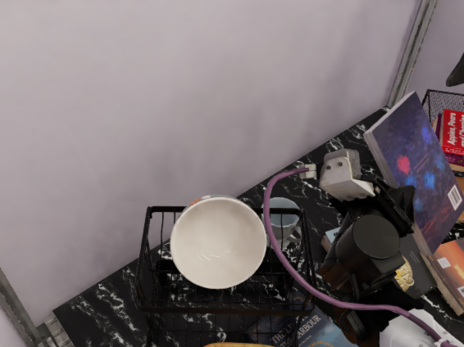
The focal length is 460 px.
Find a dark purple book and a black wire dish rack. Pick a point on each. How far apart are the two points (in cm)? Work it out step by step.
Dark purple book: pixel (411, 137), depth ≈ 71.7 cm
Black wire dish rack: pixel (279, 269), depth ≈ 97.2 cm
Offset in the image plane ≈ 29.4 cm
Depth offset = 97.2 - 71.7 = 25.5 cm
Straight-line distance = √(offset in the image plane² + depth offset²) = √(29.4² + 25.5²) = 38.9 cm
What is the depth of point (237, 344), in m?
0.846
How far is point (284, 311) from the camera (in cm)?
68.2
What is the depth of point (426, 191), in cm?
71.9
